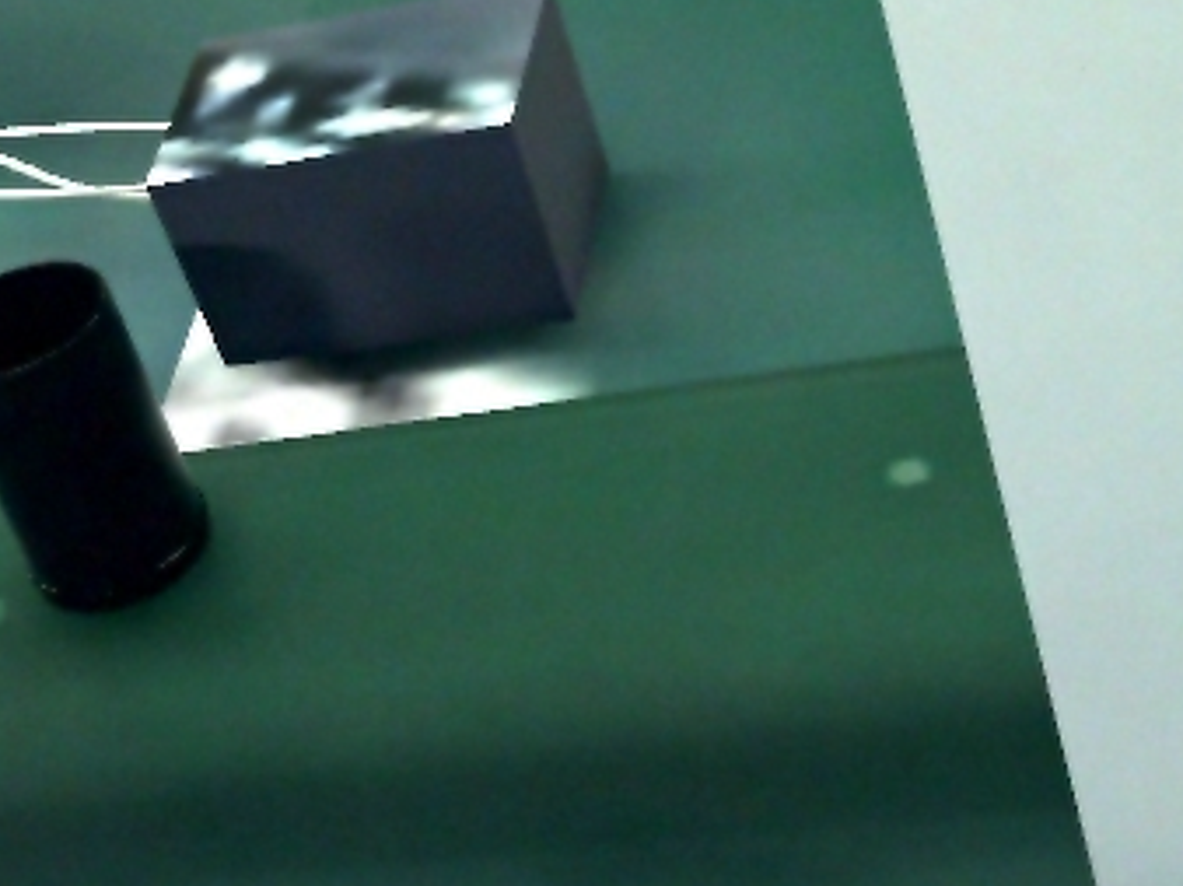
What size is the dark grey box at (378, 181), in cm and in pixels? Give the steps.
True size ≈ 16.1 cm
Edges: (161, 222), (601, 141)
Size in the image = √((601 - 161)² + (222 - 141)²) = 447 px
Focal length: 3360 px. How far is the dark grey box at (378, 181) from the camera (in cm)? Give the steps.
Depth = focal length × true size / size in the image = 3360 × 16.1 / 447 = 121.0 cm
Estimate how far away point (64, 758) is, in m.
1.041
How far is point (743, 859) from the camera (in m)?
0.914
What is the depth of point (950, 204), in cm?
47.8
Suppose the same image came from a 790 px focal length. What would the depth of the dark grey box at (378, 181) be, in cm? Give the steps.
Depth = focal length × true size / size in the image = 790 × 16.1 / 447 = 28.5 cm
